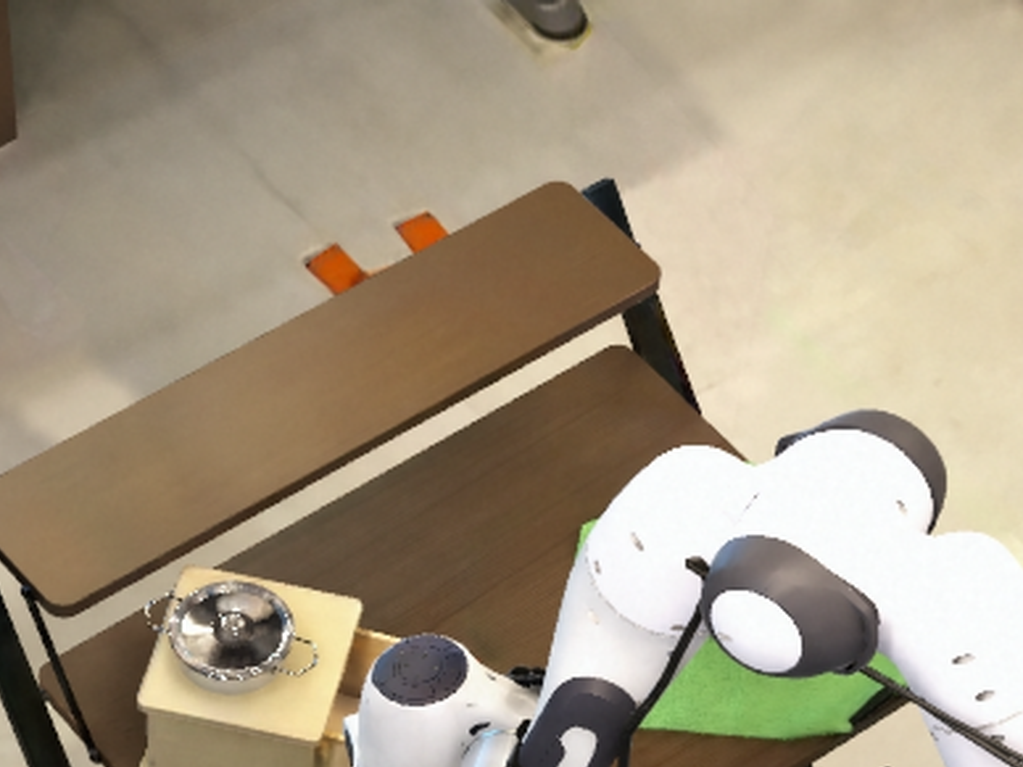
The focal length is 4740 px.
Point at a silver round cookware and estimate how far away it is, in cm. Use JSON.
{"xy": [251, 639], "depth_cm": 374.2}
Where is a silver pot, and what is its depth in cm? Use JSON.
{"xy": [259, 678], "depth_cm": 373.4}
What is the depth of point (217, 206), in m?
5.222
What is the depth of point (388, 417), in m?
3.919
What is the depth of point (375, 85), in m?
5.358
